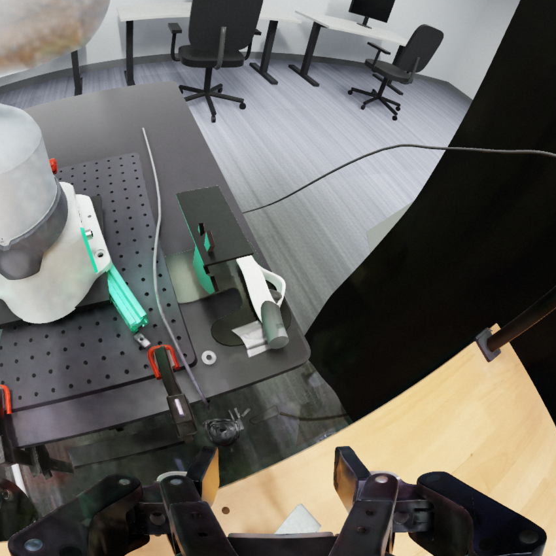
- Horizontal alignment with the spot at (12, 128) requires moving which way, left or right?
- For the spot at (12, 128), it's left.
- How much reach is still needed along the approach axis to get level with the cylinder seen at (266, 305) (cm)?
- 26.9 cm ahead.
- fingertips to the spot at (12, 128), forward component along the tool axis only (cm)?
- 1.9 cm or so.
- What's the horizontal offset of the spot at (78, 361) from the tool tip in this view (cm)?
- About 24.4 cm left, I think.
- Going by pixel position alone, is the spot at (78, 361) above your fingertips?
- Yes.
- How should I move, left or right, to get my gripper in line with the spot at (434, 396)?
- Going by the photo, right.
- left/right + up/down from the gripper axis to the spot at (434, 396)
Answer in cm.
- Move 23.5 cm right and 4.4 cm down.
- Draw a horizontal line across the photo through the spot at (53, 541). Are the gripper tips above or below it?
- In the photo, the gripper tips are above the spot at (53, 541).
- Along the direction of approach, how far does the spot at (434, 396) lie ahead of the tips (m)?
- Around 0.278 m forward.
